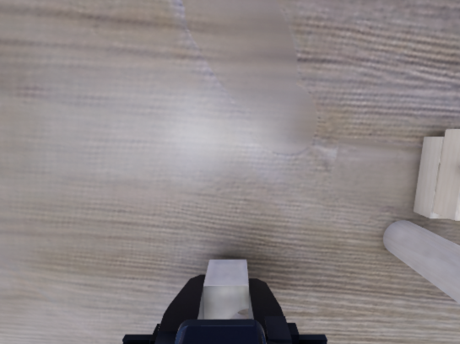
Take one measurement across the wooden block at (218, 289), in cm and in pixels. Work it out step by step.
True span ~ 2.8 cm
Edge pixels: (203, 289), (248, 289)
Span in pixels = 248 - 203 = 45 px
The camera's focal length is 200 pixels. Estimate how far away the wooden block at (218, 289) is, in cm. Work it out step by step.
Depth = focal length * true span / span in pixels = 200 * 2.8 / 45 = 12.4 cm
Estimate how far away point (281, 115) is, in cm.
15.1
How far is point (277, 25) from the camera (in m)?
0.143
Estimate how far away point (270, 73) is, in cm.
14.7
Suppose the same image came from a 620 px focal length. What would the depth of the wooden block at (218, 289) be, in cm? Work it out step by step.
Depth = focal length * true span / span in pixels = 620 * 2.8 / 45 = 38.6 cm
